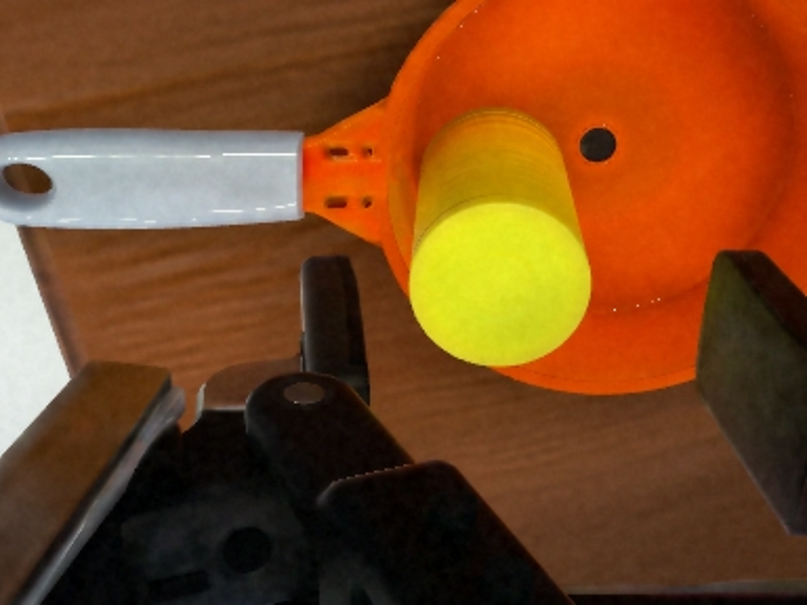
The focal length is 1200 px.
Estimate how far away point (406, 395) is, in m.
0.28
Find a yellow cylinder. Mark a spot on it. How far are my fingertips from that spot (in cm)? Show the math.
Where the fingertips would meet: pixel (524, 308), depth ≈ 16.9 cm
Yellow cylinder: pixel (486, 267), depth ≈ 19.6 cm
Forward = object depth - fingertip depth = 19.6 - 16.9 = 2.7 cm
Right of the fingertips ≈ -0.1 cm
Down from the fingertips ≈ -0.7 cm
Straight-line distance = √(forward² + right² + down²) = √(2.7² + (-0.1)² + (-0.7)²) = 2.8 cm
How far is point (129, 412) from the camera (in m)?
0.11
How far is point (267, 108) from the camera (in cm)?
25.0
